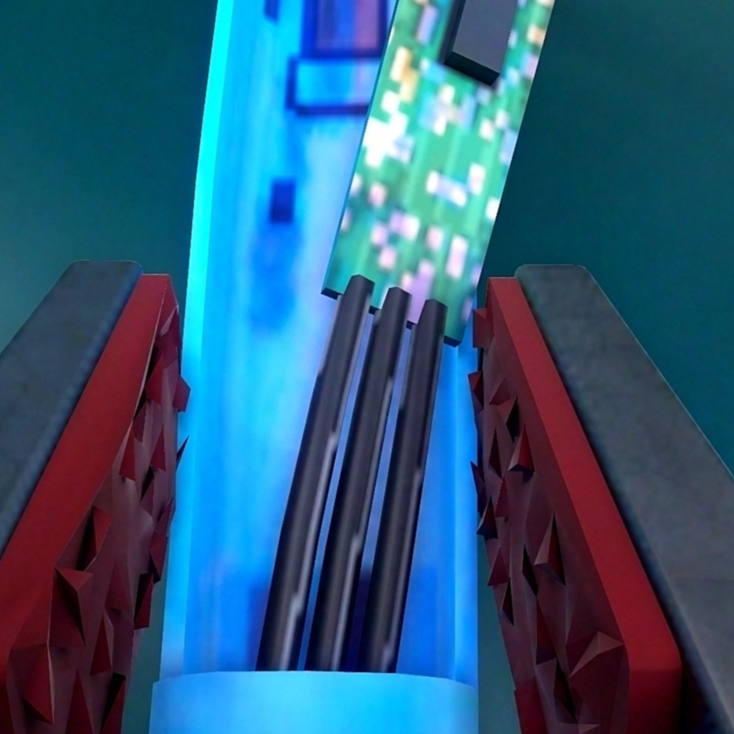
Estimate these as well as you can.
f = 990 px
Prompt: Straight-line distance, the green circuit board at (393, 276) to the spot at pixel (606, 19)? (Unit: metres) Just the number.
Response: 0.102

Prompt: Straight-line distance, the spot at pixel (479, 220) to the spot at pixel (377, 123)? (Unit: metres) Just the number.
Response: 0.011

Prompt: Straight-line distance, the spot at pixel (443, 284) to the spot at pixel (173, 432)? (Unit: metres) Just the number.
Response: 0.023

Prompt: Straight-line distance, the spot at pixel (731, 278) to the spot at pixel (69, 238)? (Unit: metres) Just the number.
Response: 0.093

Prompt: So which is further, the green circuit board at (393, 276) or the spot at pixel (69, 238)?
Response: spot at pixel (69, 238)

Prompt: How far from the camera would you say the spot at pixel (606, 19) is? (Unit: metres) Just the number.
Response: 0.157

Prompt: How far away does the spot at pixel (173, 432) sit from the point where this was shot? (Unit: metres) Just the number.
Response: 0.071

